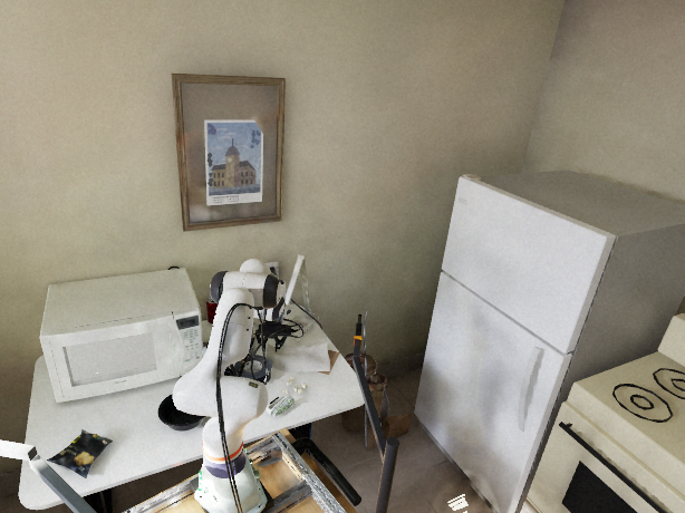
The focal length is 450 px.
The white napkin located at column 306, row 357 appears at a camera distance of 6.6 ft.
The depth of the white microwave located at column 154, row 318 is 5.5 ft.
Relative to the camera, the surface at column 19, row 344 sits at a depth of 6.2 ft.
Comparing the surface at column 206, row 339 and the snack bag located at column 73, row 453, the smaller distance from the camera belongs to the snack bag located at column 73, row 453.
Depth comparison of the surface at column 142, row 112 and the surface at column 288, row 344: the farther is the surface at column 288, row 344.
